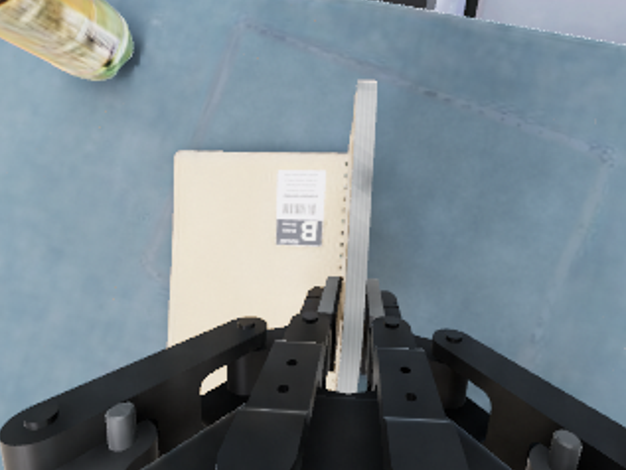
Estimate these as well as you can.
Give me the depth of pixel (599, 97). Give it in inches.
9.7 in

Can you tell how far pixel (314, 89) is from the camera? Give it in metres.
0.293 m

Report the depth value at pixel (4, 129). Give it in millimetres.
354 mm

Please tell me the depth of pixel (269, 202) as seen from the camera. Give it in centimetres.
29.0 cm

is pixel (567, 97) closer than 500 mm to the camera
yes

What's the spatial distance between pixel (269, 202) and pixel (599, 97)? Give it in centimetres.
26.1 cm

